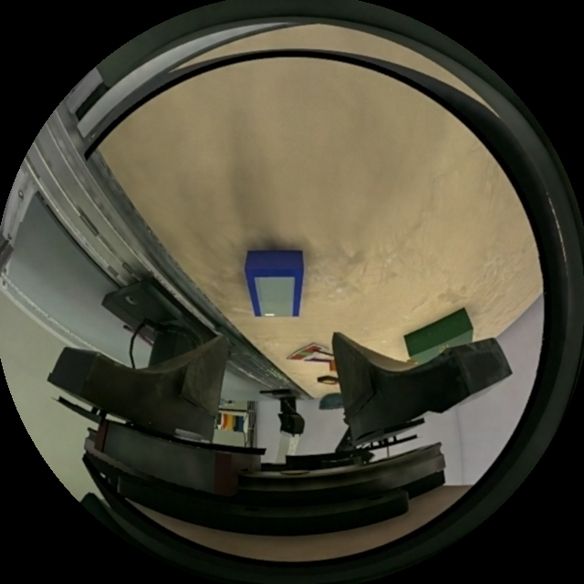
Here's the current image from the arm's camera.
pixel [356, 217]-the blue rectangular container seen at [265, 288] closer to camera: Pixel [356, 217].
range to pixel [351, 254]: 17.3 cm.
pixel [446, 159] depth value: 9.4 cm.
